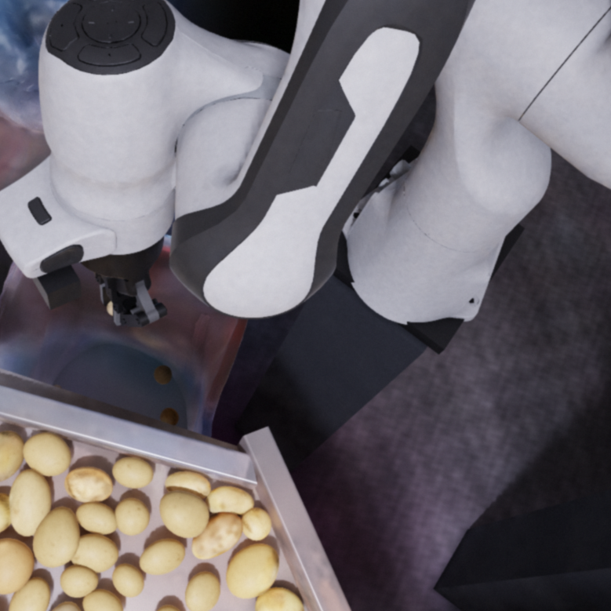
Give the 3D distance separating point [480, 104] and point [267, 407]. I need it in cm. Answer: 77 centimeters
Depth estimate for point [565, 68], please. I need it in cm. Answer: 48 centimeters
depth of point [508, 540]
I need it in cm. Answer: 124 centimeters
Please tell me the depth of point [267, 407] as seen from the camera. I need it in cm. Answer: 121 centimeters
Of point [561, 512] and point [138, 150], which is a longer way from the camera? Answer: Point [561, 512]
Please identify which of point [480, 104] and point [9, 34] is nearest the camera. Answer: Point [480, 104]
